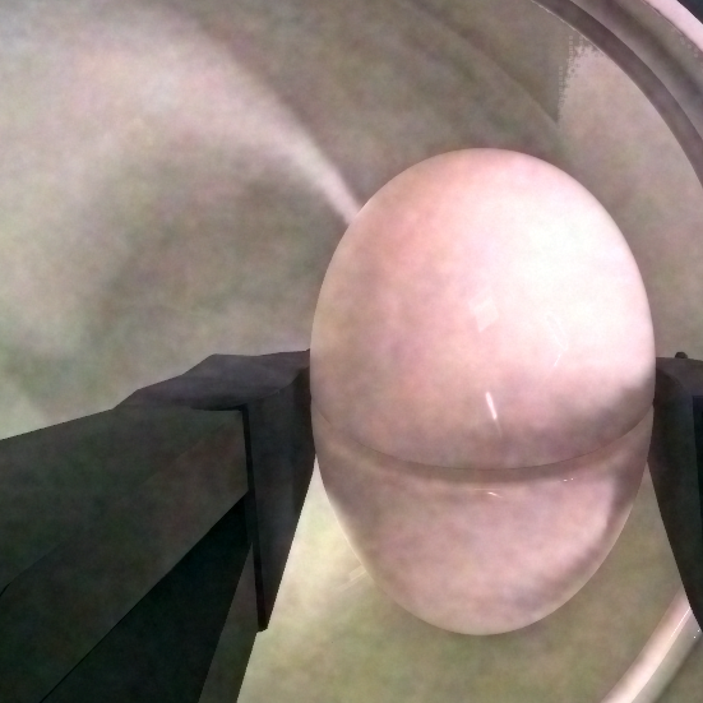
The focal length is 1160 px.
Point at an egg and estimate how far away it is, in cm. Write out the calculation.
Position in the image: (415, 329)
Opposite edges: (315, 309), (650, 309)
Span in pixels = 650 - 315 = 335 px
Actual span ≈ 3.3 cm
Depth = focal length × actual span / span in pixels = 1160 × 3.3 / 335 = 11.4 cm
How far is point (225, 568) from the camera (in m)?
0.107
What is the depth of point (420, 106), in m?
0.157
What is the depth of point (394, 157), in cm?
15.8
